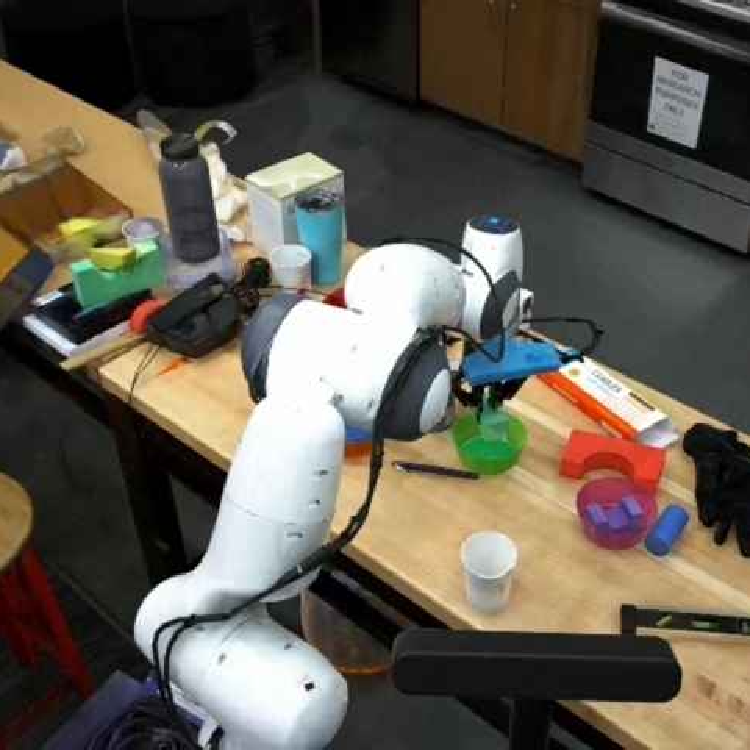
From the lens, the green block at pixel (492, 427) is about 166 centimeters away.
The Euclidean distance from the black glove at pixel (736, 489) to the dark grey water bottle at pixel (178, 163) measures 111 centimeters.
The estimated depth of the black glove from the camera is 164 centimeters.
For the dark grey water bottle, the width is 9 centimeters.
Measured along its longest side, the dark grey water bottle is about 24 centimeters.
